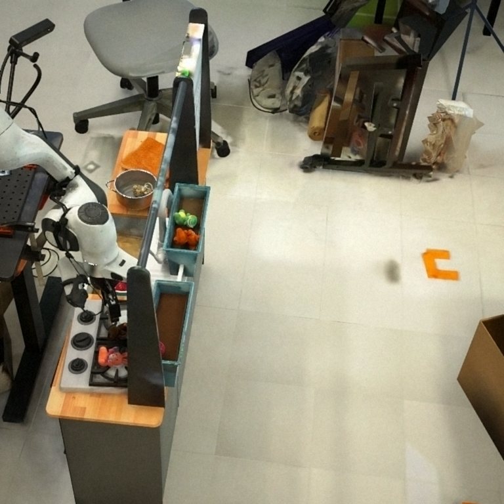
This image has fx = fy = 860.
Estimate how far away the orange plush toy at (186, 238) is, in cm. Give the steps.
True size: about 6.1 cm
Opposite edges: (176, 234), (197, 242)
Size in the image = sqrt((197 - 176)^2 + (242 - 234)^2) = 22 px
Distance from the camera = focal length * true size / size in the image = 860 * 6.1 / 22 = 238.5 cm
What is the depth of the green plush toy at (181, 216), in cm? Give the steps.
True size: about 6.7 cm
Opposite edges: (174, 213), (195, 224)
Size in the image = sqrt((195 - 174)^2 + (224 - 213)^2) = 24 px
Distance from the camera = focal length * true size / size in the image = 860 * 6.7 / 24 = 240.1 cm
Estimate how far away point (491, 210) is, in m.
3.576
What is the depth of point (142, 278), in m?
1.807
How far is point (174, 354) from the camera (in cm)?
211.6
